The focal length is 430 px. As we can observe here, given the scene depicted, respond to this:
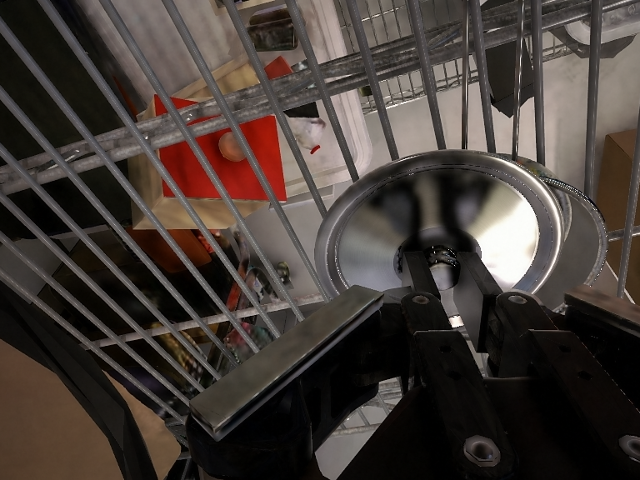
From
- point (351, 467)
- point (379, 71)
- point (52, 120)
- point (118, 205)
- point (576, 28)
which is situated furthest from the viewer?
point (118, 205)

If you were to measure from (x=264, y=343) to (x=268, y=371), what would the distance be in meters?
0.246

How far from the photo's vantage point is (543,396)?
8.6 cm

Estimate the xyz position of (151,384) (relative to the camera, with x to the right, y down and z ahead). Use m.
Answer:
(-0.292, 0.253, 0.774)

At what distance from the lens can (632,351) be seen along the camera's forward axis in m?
0.101

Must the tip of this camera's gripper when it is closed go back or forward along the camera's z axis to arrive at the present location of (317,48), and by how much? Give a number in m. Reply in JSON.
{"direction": "forward", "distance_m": 0.391}

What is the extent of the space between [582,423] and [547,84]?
0.947m

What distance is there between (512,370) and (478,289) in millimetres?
31

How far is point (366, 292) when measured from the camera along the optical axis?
0.394 feet

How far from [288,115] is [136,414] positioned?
1.160 feet

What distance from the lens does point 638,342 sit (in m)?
0.100

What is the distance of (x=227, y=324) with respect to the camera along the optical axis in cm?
89.4

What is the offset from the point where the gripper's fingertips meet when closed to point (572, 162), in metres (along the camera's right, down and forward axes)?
(0.544, -0.195, 0.785)

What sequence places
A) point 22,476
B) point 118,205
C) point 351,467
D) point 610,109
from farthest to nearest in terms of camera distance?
point 610,109
point 118,205
point 22,476
point 351,467

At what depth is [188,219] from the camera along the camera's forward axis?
43.8 centimetres

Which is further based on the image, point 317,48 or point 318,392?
point 317,48

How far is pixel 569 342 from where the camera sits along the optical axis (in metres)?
0.093

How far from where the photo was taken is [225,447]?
3.04 inches

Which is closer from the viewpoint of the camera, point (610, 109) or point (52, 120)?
point (52, 120)

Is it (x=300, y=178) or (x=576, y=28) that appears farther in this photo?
(x=300, y=178)

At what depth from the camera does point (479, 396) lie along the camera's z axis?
0.079m

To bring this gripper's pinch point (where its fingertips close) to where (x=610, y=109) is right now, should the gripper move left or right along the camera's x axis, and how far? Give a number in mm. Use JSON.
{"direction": "right", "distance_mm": 576}

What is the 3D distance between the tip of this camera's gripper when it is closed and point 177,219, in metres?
0.326

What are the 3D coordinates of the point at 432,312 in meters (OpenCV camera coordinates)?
(0.031, 0.020, 0.115)

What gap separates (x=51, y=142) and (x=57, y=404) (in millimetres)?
437

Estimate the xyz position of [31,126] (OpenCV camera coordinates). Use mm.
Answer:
(-118, -47, 186)

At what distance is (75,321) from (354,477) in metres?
1.241
